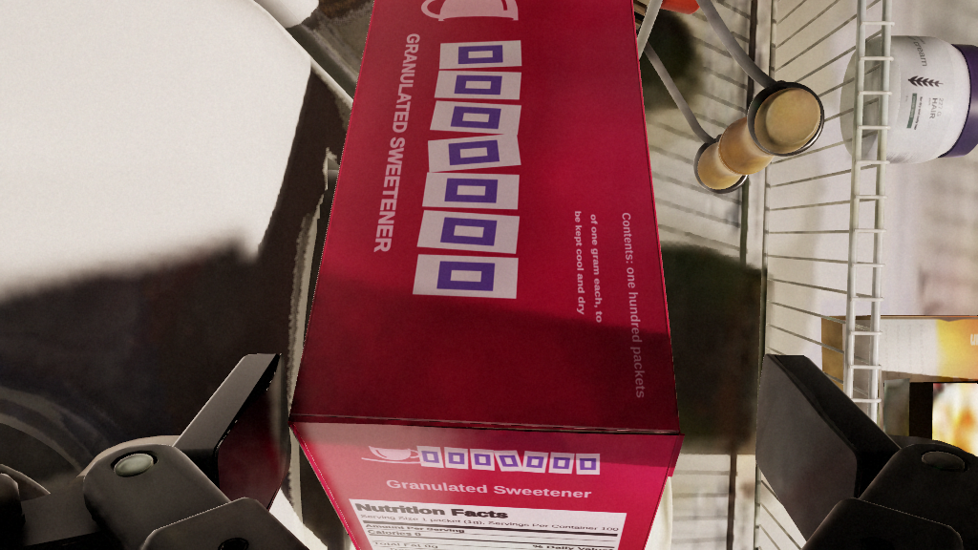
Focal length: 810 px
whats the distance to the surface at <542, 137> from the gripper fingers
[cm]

5.2

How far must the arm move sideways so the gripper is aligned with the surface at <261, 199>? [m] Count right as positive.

-0.053

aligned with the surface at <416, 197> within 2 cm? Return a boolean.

false

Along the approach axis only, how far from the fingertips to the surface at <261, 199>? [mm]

17

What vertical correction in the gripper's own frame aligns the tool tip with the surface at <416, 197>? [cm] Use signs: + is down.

-3.2

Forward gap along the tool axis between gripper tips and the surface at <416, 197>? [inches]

0.7

